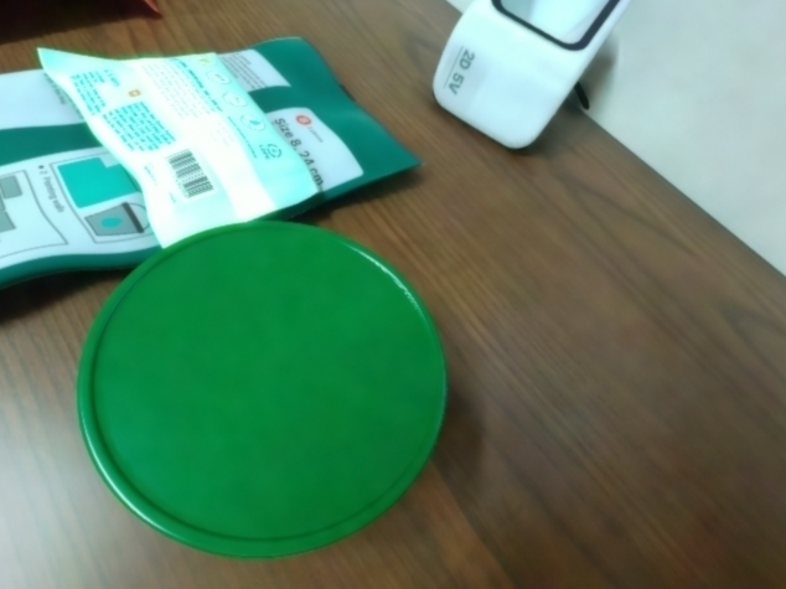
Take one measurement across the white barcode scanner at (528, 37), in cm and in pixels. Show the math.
Actual size ~ 8.8 cm
Endpoints: (473, 0), (581, 74)
Size in pixels = sqrt((581 - 473)**2 + (74 - 0)**2) = 131 px
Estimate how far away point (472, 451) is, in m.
0.16
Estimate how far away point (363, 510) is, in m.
0.06
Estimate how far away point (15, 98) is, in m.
0.18
